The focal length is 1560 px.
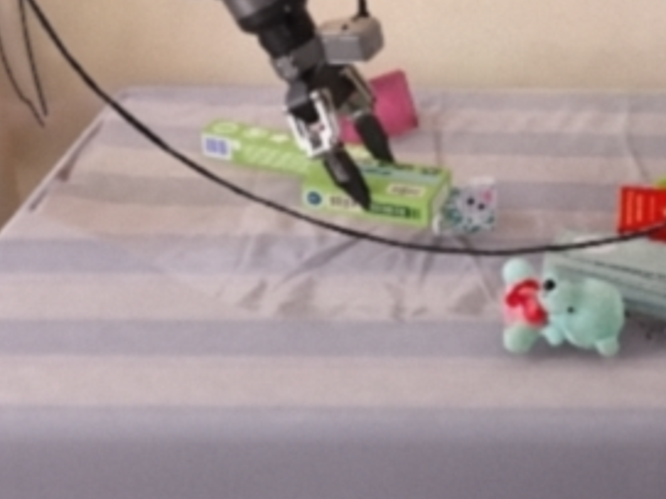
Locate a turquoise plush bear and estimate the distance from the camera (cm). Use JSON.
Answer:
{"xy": [595, 315], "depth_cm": 126.1}

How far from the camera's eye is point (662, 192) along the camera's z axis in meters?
1.446

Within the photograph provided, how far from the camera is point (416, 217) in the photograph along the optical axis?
1.376m

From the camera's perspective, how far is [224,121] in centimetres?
163.4

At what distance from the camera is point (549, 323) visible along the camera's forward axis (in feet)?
4.199

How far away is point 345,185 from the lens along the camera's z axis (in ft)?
4.529

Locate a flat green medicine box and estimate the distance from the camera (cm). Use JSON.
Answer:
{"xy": [394, 200], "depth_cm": 137.6}
